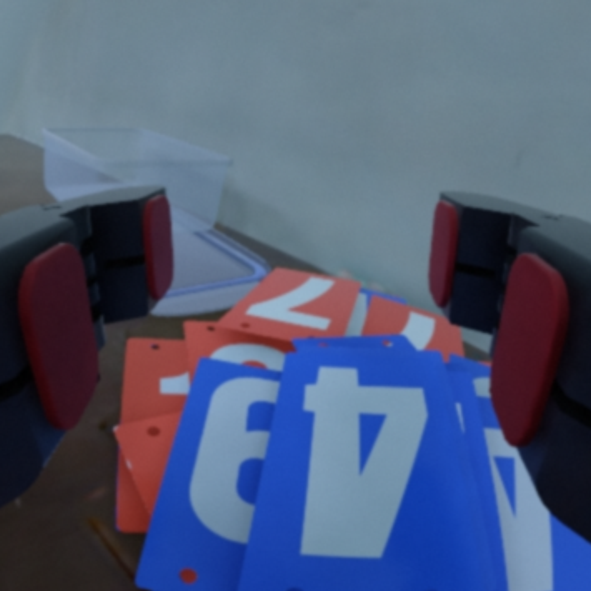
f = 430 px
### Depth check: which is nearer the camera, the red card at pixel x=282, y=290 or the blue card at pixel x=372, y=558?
The blue card

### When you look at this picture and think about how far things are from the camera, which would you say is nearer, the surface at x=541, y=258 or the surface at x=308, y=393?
The surface at x=541, y=258

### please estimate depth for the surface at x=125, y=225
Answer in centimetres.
12.3cm

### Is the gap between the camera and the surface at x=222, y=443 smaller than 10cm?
Nope

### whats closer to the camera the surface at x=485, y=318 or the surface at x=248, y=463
The surface at x=485, y=318

